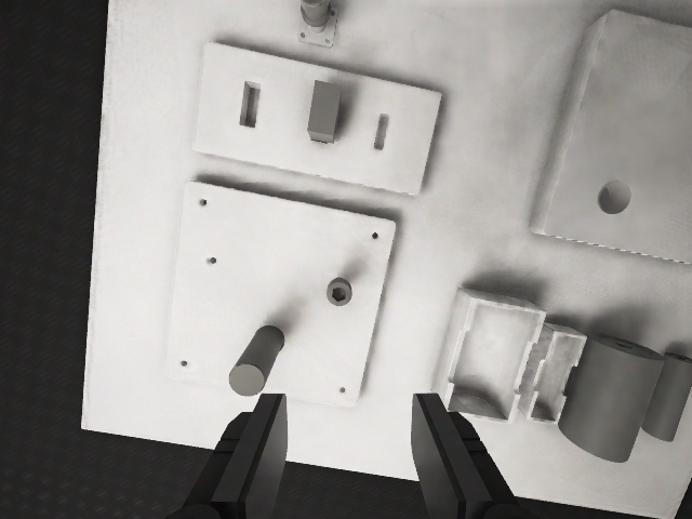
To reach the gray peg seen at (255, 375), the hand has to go left.
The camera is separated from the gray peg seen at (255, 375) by 13.2 cm.
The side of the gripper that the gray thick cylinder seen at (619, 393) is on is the right.
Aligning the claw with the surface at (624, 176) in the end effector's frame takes 13.8 cm to the right and 7.9 cm up.
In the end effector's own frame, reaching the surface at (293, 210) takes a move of 2.8 cm to the left, 6.2 cm up and 8.2 cm forward.
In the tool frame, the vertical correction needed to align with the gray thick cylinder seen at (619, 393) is 2.9 cm down.
